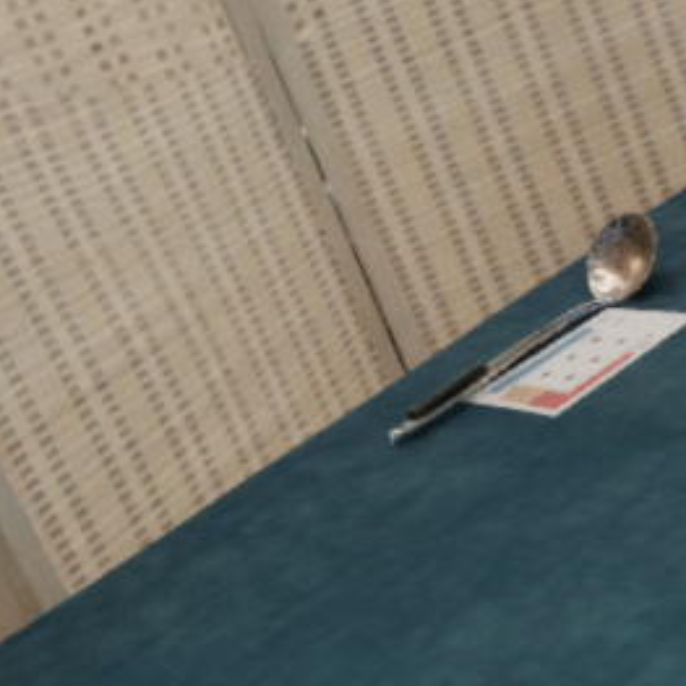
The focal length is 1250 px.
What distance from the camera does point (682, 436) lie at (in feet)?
2.351

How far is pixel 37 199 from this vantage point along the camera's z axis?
96.4cm

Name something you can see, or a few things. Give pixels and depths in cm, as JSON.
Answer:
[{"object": "white printed card", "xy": [541, 382], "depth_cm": 86.9}, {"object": "silver ladle", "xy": [632, 238], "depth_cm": 97.1}]

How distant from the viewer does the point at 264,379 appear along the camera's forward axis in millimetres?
1128

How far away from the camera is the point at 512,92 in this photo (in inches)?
49.20

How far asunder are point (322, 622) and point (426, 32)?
27.97 inches

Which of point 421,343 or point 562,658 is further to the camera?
point 421,343

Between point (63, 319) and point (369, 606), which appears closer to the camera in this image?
point (369, 606)

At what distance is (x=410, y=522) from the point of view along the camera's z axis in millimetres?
754

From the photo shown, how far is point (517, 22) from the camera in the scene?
4.056 feet

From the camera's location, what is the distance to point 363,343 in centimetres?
124.4

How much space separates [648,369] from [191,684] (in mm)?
352

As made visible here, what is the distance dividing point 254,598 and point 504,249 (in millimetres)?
628

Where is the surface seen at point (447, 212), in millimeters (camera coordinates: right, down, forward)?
(106, -132, 1261)

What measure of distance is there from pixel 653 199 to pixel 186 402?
0.559 meters

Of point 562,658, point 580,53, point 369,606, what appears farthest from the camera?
point 580,53

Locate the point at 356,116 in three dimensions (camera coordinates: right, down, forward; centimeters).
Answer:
(1.3, -22.5, 122.4)

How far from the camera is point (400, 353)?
127.1cm
